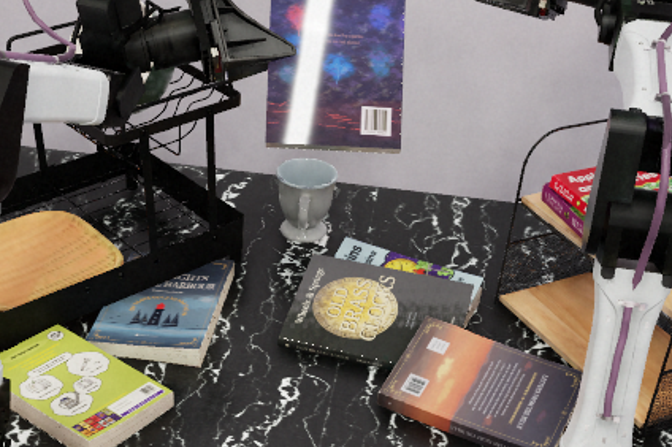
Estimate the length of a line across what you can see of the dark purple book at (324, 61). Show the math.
Actual span ≈ 13.7 cm
Edge pixels: (280, 60), (403, 64)
Span in the image = √((403 − 280)² + (64 − 60)²) = 123 px
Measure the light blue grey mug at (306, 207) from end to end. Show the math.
Actual span ≈ 12.1 cm
Edge pixels: (306, 158), (306, 242)
Span in the image = 242 − 158 = 84 px
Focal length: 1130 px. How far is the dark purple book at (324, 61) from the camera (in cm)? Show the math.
Depth = focal length × actual span / span in the image = 1130 × 13.7 / 123 = 125.9 cm
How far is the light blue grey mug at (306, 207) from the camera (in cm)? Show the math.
Depth = focal length × actual span / span in the image = 1130 × 12.1 / 84 = 162.8 cm
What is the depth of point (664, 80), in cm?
97.3
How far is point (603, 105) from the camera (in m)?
1.66
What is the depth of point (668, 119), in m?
0.92
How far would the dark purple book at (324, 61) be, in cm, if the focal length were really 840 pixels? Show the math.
Depth = focal length × actual span / span in the image = 840 × 13.7 / 123 = 93.6 cm
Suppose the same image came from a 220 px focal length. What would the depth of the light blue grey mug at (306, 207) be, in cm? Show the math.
Depth = focal length × actual span / span in the image = 220 × 12.1 / 84 = 31.7 cm
